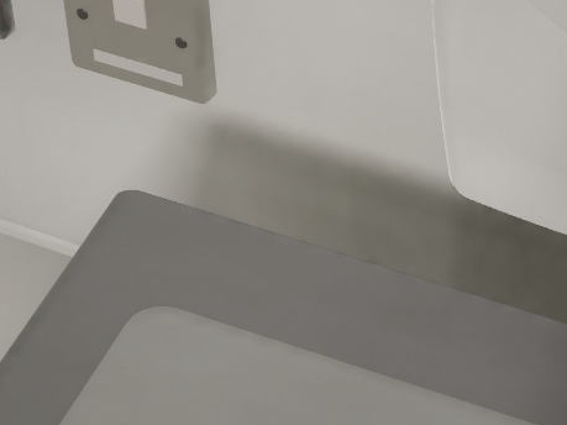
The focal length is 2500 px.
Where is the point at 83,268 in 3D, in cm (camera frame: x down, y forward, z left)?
(2.5, 113.1, 9.1)

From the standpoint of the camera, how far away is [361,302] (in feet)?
3.655

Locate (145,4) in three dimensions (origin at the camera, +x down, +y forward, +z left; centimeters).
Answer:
(-10.8, 129.9, 7.2)

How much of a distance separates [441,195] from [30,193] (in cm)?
28.0

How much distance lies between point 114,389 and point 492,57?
21.7 centimetres

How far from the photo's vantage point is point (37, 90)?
1401 millimetres

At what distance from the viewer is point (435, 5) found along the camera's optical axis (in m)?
1.037

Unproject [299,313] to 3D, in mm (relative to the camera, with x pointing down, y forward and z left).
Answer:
(45, 1110, -7)

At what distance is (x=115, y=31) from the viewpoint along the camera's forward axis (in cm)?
132.5

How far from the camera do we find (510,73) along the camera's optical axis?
103.7 centimetres

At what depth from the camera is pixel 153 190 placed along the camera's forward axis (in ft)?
4.647

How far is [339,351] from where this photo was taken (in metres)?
1.094

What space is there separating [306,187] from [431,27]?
0.158 m

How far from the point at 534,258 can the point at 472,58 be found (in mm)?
289

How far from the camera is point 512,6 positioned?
1.010m

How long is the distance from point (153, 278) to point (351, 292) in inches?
3.52

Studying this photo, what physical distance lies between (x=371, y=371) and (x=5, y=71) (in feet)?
1.312

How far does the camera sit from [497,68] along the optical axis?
1.039 meters
